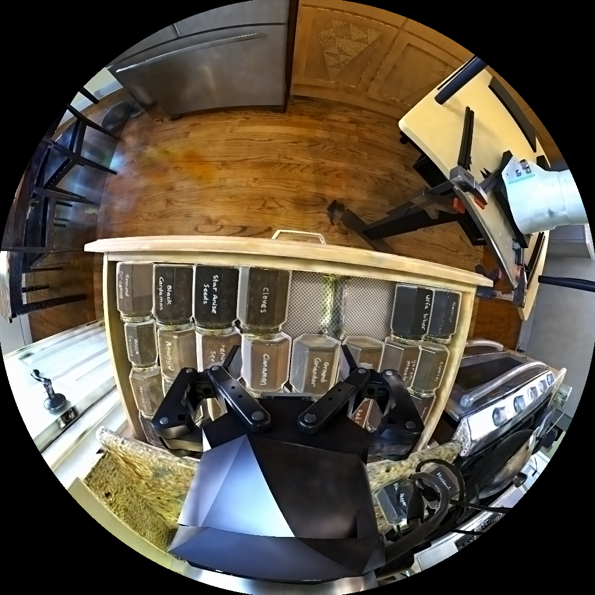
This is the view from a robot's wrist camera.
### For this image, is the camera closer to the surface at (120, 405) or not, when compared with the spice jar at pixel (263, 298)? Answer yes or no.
No

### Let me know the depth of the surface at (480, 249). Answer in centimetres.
118.1cm

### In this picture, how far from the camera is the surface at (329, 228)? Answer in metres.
1.085m

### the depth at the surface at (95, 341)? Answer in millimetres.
573mm

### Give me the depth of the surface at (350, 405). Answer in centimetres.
11.0cm

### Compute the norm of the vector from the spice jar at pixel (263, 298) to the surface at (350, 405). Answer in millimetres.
188mm

